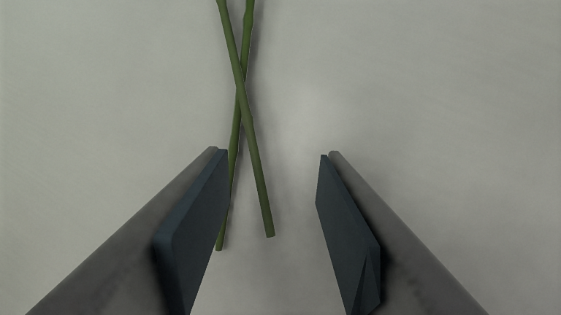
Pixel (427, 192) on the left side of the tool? no
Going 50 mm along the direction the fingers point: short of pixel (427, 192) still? no
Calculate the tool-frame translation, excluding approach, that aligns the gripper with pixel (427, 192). Move 8.2 cm right and 2.4 cm down.
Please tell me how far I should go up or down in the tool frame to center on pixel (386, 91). The gripper should go 2.5 cm up.
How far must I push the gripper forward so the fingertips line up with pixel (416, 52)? Pixel (416, 52): 6.1 cm.
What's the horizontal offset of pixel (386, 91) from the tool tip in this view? Roughly 6.3 cm right for pixel (386, 91).
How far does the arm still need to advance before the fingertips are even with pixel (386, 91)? Approx. 5.5 cm.
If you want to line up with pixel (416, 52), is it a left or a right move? Right, that's it.
